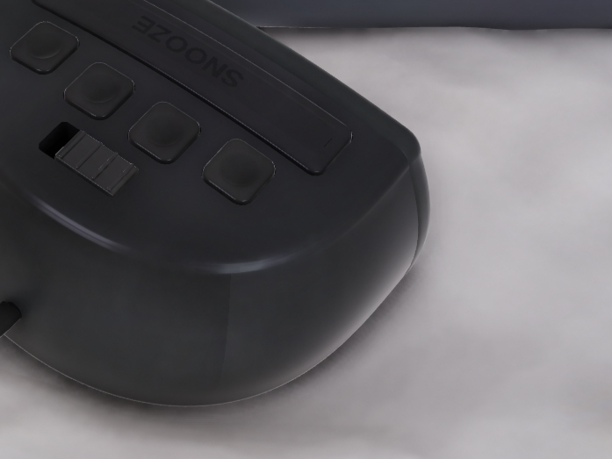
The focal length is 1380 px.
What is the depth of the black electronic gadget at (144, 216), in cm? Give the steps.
True span ≈ 7.5 cm
Edge pixels: (50, 367), (261, 29)
Apparent span = √((261 - 50)² + (367 - 29)²) = 398 px
Depth = focal length × true span / apparent span = 1380 × 7.5 / 398 = 26.0 cm
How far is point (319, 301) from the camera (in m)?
0.246
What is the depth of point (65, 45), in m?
0.262
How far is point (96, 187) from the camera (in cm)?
24.3
